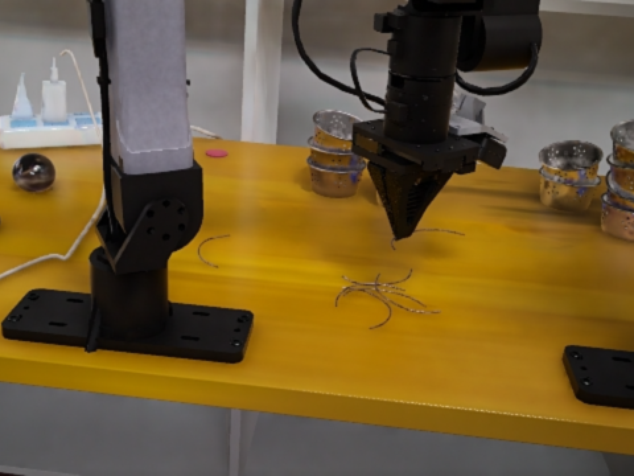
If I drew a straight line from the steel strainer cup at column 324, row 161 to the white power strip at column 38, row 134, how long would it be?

About 15.6 inches.

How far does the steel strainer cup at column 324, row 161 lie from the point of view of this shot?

About 37.2 inches.

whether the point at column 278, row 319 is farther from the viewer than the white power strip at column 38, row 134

No.

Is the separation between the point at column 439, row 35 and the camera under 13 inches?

No.

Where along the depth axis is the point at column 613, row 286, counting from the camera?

About 31.5 inches.

